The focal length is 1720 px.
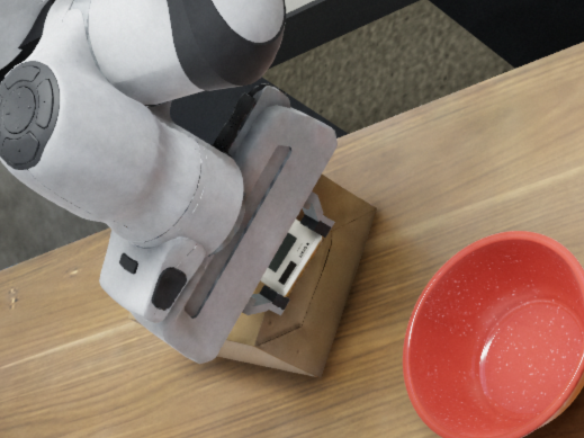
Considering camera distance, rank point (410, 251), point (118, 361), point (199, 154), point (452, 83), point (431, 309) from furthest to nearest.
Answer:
point (452, 83)
point (118, 361)
point (410, 251)
point (431, 309)
point (199, 154)

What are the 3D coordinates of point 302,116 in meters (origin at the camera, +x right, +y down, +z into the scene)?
(0.007, -0.074, 1.249)

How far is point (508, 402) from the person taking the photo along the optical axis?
1.258 m

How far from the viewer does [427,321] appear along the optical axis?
50.34 inches

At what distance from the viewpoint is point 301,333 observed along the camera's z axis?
53.70 inches

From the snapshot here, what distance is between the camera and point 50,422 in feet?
5.200

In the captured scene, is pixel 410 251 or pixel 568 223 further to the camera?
pixel 410 251

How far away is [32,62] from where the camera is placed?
1.127 meters

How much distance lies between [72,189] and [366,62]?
1.673 meters

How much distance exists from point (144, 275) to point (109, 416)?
1.184 ft

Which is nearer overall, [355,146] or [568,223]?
[568,223]

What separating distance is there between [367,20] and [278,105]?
5.131 ft

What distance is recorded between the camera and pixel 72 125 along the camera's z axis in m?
1.106

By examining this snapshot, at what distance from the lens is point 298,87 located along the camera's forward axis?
9.341ft

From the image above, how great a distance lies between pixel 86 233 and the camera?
261.9 cm

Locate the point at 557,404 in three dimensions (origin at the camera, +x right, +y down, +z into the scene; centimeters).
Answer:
(18.0, 12.6, 116.5)

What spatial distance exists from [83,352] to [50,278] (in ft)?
0.351

